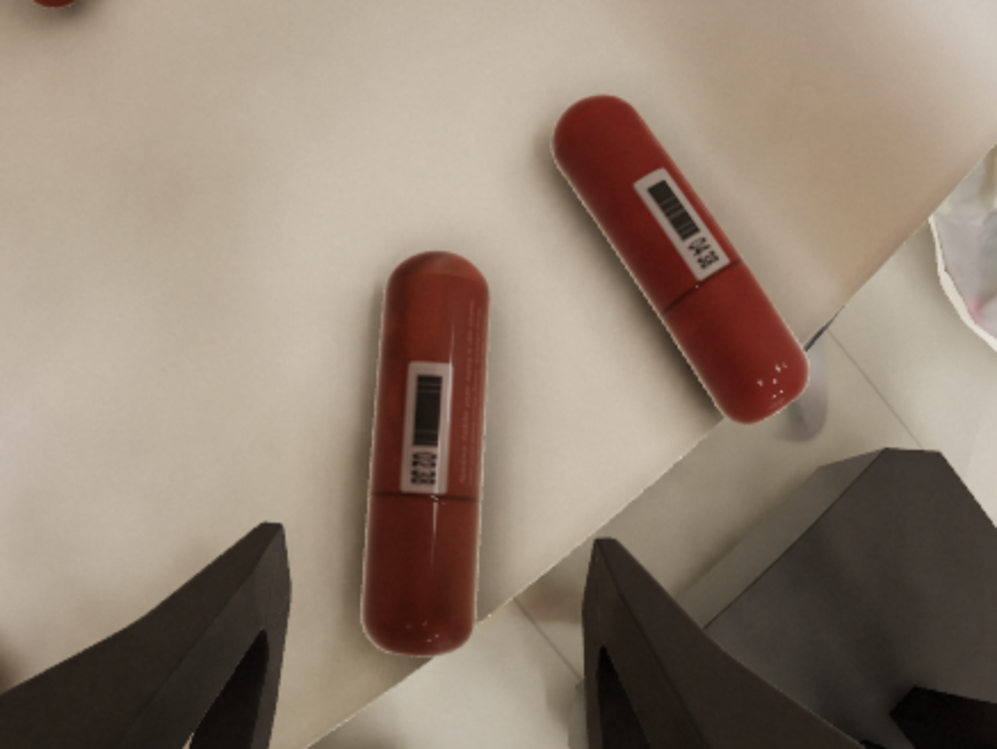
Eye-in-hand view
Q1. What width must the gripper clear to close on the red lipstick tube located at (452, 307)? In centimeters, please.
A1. 2.1 cm

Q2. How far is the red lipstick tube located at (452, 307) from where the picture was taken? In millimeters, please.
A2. 154 mm

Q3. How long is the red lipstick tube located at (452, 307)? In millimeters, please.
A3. 76 mm

